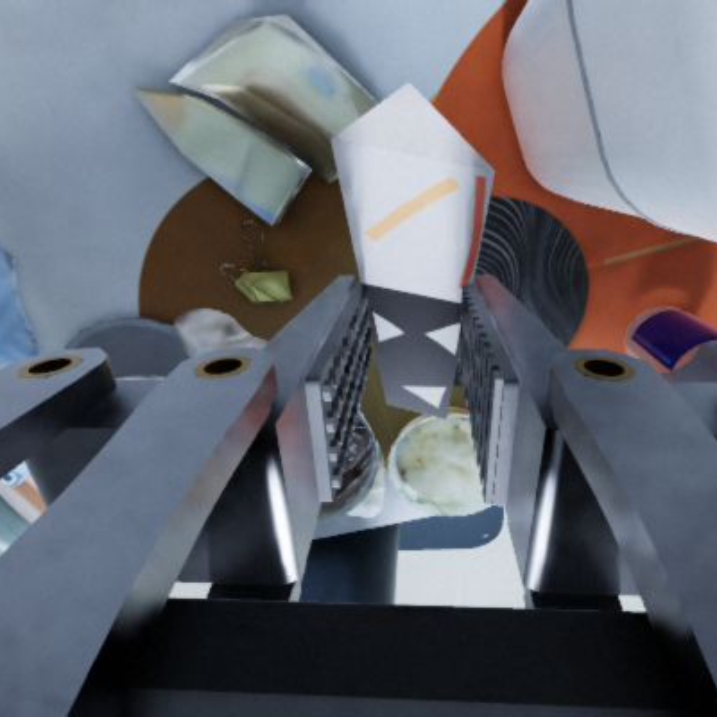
forward reach from the jaw tips to the small yellow-green box at (x=273, y=282): 233 mm.
the small yellow-green box at (x=273, y=282) sideways correction: Left: 116 mm.
